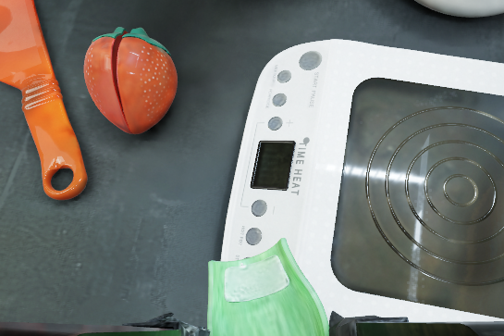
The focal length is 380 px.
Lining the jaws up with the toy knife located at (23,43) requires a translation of 6.3 inches left and 5.1 inches up.
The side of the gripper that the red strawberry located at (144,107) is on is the left.
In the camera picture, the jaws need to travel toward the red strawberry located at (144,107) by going up.
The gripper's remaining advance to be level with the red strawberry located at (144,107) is 4.0 inches.
